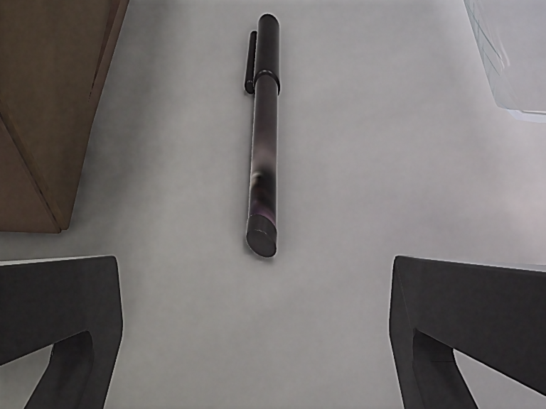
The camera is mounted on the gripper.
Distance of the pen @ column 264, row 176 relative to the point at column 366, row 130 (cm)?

roughly 5.5cm

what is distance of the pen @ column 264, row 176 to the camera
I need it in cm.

roughly 18.9cm

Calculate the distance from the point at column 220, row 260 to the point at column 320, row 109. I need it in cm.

roughly 8.4cm

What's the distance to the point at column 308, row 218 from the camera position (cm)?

roughly 19.0cm

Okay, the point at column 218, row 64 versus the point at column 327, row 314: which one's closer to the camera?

the point at column 327, row 314

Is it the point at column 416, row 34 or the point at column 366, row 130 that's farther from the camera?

the point at column 416, row 34

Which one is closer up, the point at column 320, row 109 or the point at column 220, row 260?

the point at column 220, row 260

